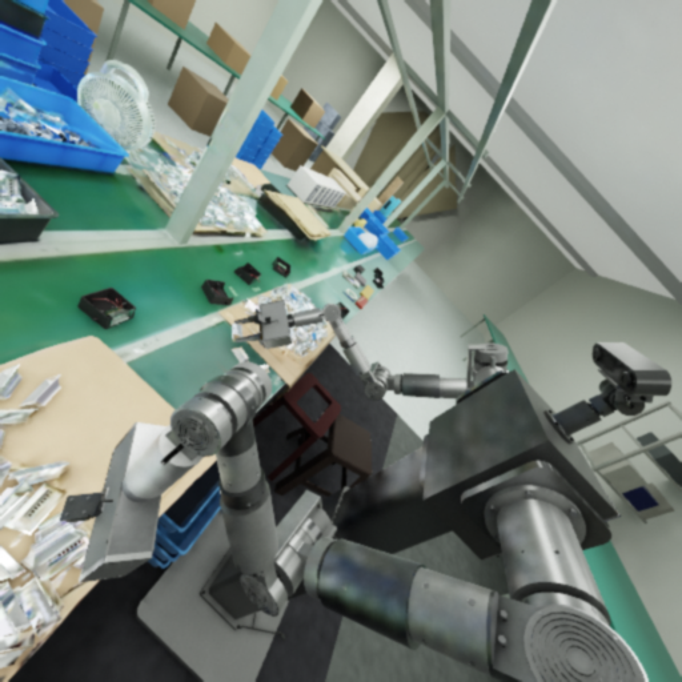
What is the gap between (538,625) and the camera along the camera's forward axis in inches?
12.18

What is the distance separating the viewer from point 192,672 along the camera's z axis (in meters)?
0.972

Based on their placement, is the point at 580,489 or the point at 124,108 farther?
the point at 124,108

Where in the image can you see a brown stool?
(349, 448)

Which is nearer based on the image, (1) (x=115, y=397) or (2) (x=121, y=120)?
(1) (x=115, y=397)

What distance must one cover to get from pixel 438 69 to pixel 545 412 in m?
2.046

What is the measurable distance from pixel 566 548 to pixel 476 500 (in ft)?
0.432

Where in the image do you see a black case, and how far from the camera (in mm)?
(104, 317), 717 mm

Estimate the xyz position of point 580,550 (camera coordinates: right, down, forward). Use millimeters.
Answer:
(318, 279, 405)

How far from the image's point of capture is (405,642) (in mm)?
338

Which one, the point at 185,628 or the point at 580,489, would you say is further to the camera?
the point at 185,628

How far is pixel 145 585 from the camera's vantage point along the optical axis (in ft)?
3.438

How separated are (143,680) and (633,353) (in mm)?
1540

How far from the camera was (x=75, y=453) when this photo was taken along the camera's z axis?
1.697ft

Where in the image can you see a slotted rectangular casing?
[53, 569]

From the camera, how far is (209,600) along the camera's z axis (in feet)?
3.587

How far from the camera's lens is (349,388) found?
8.805 feet

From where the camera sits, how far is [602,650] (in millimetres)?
280

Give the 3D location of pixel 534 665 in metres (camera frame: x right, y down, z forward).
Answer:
(0.181, 0.303, 0.284)

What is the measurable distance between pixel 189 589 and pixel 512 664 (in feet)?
3.965
